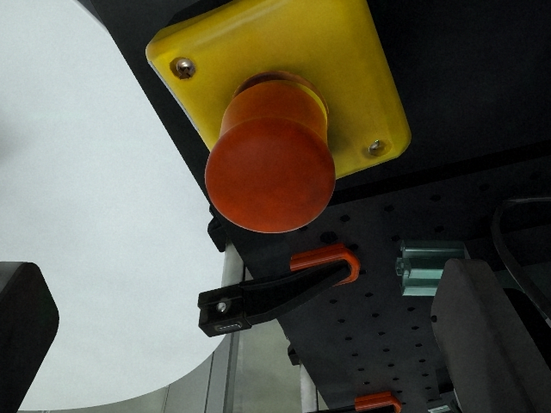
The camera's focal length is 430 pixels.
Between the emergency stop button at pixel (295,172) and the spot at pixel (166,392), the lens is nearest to the emergency stop button at pixel (295,172).
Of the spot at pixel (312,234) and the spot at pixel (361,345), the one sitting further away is the spot at pixel (361,345).
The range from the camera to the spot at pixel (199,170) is 242 mm.
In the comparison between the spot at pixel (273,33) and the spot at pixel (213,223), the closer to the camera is the spot at pixel (273,33).
